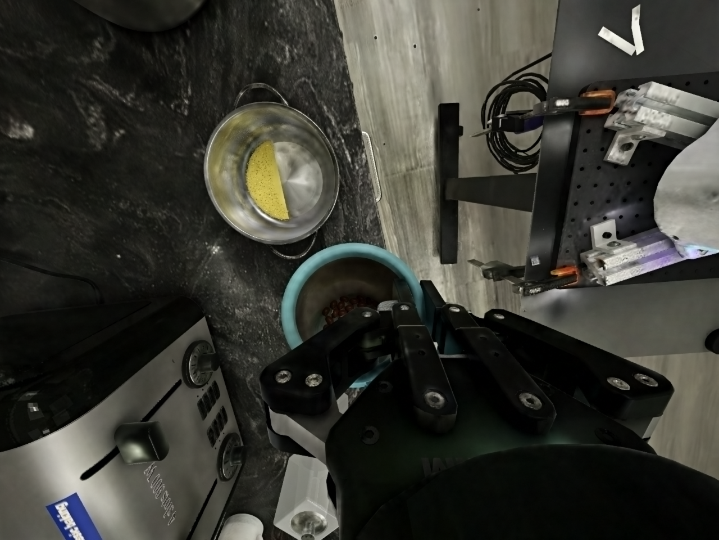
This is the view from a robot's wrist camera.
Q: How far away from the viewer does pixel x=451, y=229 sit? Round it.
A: approximately 43 in
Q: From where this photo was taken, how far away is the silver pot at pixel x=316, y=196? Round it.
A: approximately 12 in
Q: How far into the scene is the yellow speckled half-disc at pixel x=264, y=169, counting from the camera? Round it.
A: approximately 11 in
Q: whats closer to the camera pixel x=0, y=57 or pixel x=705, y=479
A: pixel x=705, y=479
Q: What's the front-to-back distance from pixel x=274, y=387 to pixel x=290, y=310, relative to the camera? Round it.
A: approximately 3 in
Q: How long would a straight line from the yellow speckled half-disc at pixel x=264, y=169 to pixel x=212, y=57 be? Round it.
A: approximately 4 in
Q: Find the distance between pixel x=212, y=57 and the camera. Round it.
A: approximately 10 in
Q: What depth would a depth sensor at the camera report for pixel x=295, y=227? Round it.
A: approximately 12 in
